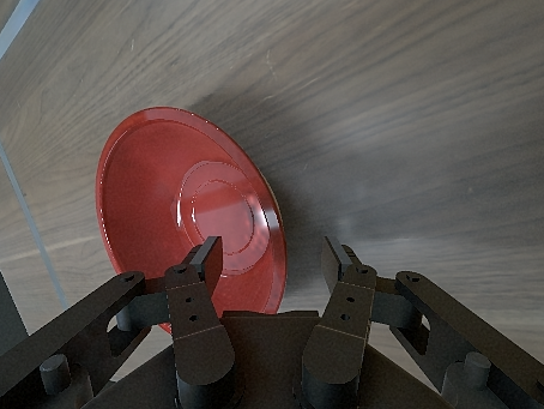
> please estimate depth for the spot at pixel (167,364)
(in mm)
65 millimetres
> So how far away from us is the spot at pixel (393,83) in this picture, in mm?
143 millimetres
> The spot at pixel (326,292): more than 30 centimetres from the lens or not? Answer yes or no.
No
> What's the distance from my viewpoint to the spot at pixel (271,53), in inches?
6.7 inches
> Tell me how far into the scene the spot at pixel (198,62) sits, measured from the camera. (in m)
0.199 metres
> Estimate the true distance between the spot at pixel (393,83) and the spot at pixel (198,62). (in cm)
13.9 centimetres
